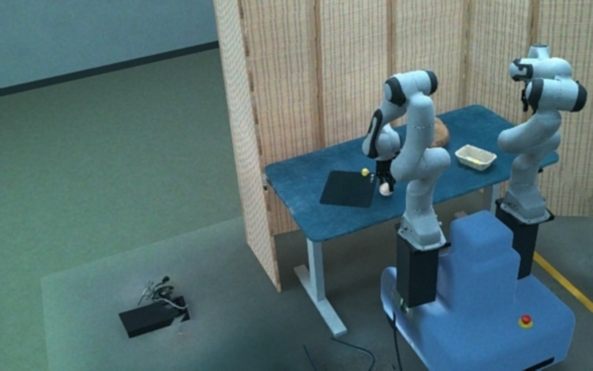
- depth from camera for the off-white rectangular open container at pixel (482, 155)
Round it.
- approx. 3.1 m
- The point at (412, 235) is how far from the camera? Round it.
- approx. 2.6 m
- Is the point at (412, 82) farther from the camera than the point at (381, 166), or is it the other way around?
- the point at (381, 166)
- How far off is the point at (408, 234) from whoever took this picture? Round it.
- approx. 2.7 m
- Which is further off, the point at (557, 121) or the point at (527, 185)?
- the point at (527, 185)
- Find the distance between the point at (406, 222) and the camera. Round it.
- approx. 2.7 m
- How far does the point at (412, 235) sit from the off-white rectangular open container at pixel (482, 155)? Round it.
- approx. 0.8 m
